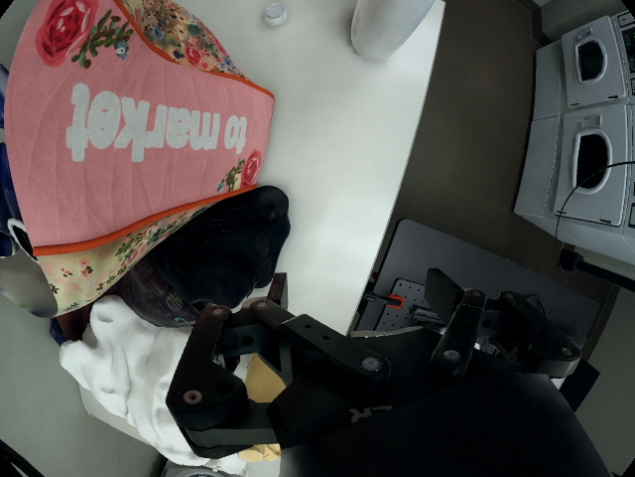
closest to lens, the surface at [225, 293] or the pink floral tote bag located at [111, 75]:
the pink floral tote bag located at [111, 75]
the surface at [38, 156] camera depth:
101 mm
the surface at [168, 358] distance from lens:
383 mm
